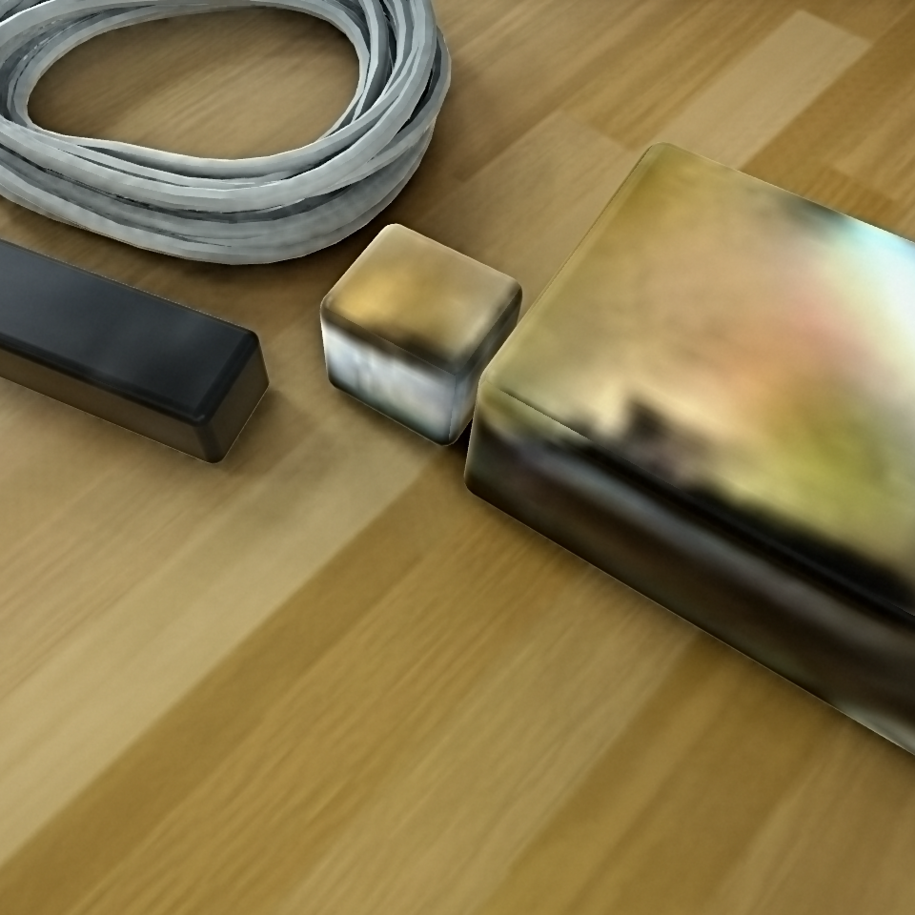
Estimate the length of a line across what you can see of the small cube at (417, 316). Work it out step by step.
Actual size ≈ 3.8 cm
Edge pixels: (373, 408), (450, 248)
Apparent size = √((450 - 373)² + (408 - 248)²) = 178 px
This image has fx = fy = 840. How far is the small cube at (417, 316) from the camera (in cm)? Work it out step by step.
Distance from the camera = focal length × actual size / apparent size = 840 × 3.8 / 178 = 17.9 cm
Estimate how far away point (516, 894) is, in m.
0.145
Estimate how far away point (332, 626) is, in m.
0.169
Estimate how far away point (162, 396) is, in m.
0.171
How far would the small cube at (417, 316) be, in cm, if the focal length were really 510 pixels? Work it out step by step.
Distance from the camera = focal length × actual size / apparent size = 510 × 3.8 / 178 = 10.9 cm
